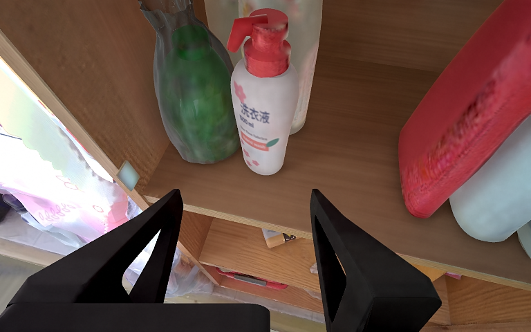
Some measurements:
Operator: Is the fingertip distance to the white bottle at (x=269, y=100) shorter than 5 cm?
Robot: No
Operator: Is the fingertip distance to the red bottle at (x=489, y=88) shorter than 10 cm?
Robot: No
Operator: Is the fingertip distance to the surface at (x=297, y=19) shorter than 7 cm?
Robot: No
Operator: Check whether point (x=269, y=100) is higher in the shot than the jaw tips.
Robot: Yes
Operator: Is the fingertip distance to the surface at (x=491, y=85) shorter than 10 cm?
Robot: No
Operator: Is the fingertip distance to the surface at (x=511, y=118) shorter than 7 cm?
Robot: No
